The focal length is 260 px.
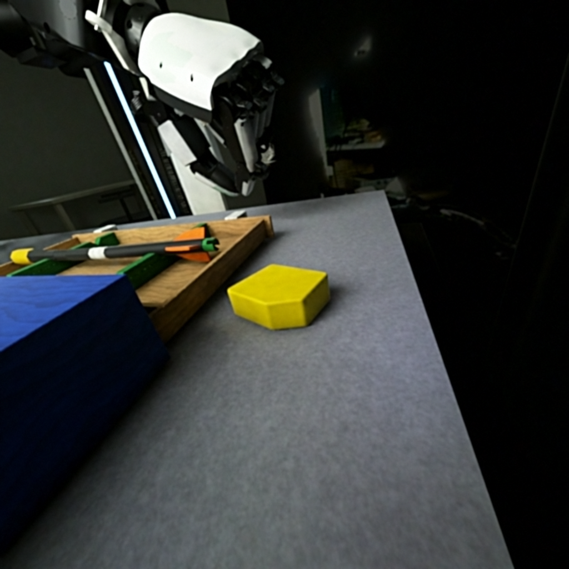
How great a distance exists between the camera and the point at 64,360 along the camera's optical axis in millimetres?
90

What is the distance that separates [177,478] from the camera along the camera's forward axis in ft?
0.28

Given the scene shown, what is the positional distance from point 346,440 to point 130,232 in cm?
34.8

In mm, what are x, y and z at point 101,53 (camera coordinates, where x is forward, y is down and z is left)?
(232, -208, 165)

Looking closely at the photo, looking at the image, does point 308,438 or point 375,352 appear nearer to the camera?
point 308,438

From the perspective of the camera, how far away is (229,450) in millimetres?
91

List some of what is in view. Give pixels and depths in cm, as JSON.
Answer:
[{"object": "yellow block", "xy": [297, 297], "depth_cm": 13.4}, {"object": "arrow", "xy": [194, 250], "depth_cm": 20.9}]

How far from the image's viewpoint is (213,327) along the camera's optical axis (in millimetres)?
157

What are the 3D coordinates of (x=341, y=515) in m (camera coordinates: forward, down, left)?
(0.070, 0.063, -0.016)

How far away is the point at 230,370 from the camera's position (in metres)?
0.12

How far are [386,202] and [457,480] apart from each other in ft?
1.02

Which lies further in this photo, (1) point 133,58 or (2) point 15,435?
(1) point 133,58

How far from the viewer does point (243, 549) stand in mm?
68

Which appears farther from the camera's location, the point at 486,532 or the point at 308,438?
the point at 308,438

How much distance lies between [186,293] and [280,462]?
0.352 feet

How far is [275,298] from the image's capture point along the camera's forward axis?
0.449 ft

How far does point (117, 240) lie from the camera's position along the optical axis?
341mm

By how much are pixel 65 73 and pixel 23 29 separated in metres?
0.12
